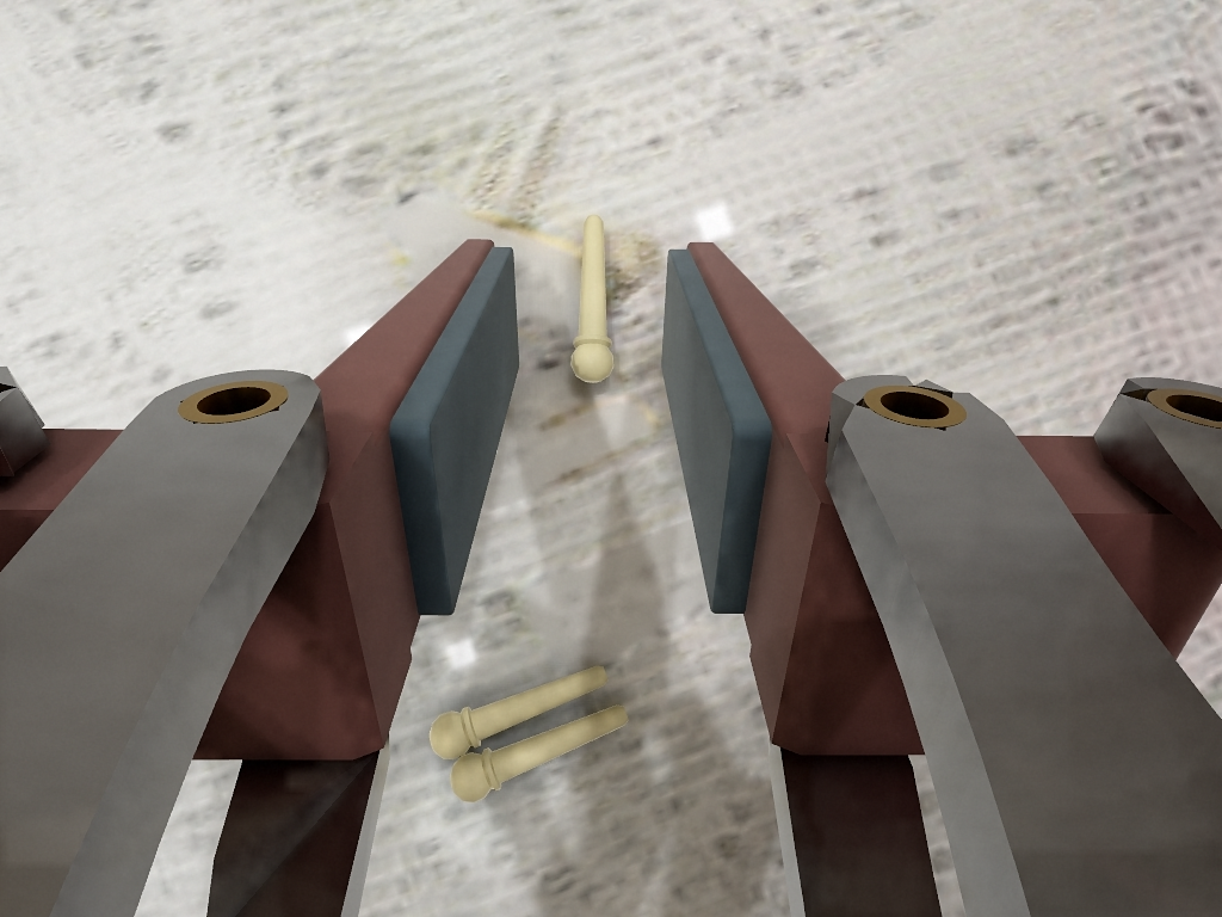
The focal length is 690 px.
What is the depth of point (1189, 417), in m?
0.042
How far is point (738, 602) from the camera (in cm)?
6.1
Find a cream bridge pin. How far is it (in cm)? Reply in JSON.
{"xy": [584, 363], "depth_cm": 11.5}
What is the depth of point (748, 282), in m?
0.085
